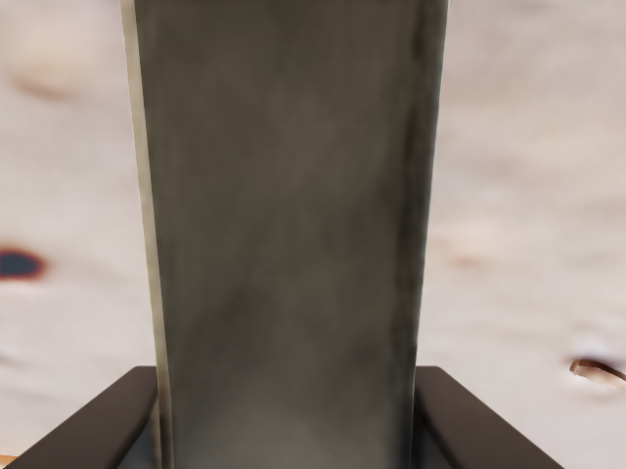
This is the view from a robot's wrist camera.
Q1. From where the camera is, is the loose wood shaving at 615,380 the more distant one compared to the spot at pixel 161,428?
A1. Yep

Q2. From where the camera is, is the spot at pixel 385,71 the more distant one compared to the spot at pixel 421,455?
A2. Nope

Q3. From where the camera is, is the spot at pixel 213,444 the more distant one compared to the spot at pixel 420,21?
A3. Yep

Q4. How far is the spot at pixel 211,443 from where the picture was taken?
A4. 86 millimeters

Q5. Please tell me the depth of the spot at pixel 165,403 as seen from the camera.
A5. 85 millimeters

Q6. What is the Euclidean distance between the loose wood shaving at 615,380 and the spot at pixel 420,21?
A6. 129 millimeters

Q7. What's the 3D distance the spot at pixel 161,428 to the spot at pixel 211,443?
A7. 5 millimeters

